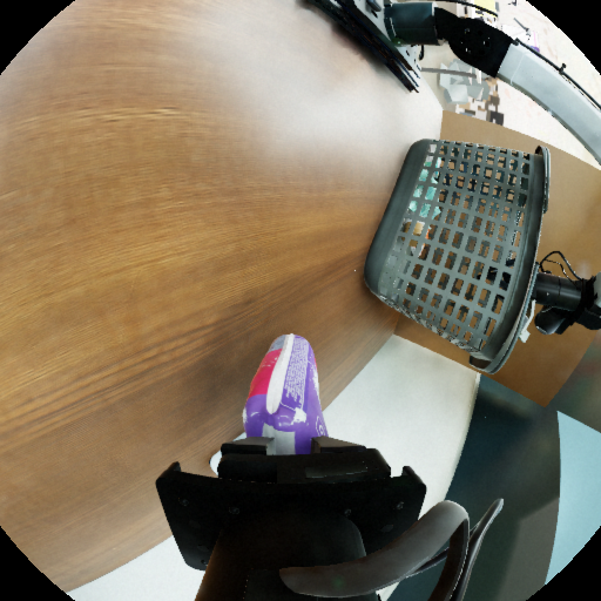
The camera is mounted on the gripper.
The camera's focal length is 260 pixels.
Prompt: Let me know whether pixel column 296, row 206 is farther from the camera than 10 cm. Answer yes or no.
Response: yes

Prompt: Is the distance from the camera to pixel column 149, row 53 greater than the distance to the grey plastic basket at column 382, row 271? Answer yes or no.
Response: no

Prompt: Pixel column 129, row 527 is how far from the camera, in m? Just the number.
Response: 0.207

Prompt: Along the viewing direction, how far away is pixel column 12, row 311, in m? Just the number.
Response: 0.084

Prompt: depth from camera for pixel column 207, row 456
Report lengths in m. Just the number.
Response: 0.297

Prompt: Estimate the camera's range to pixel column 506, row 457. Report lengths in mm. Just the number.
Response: 488

